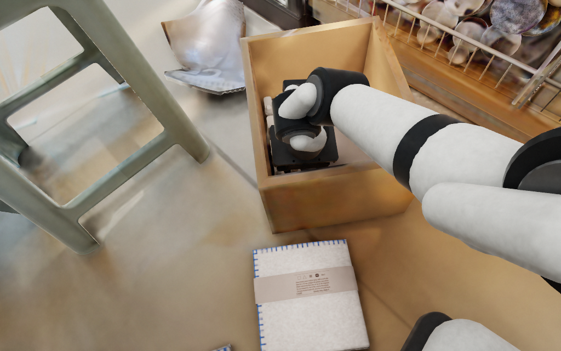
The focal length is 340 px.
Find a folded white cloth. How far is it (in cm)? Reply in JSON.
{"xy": [321, 317], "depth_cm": 54.7}
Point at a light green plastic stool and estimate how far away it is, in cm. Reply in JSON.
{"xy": [96, 22], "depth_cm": 43.6}
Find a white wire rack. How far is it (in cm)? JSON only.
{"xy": [482, 45], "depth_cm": 57.0}
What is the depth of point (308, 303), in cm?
55.8
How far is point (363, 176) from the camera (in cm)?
48.7
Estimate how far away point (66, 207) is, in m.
0.562
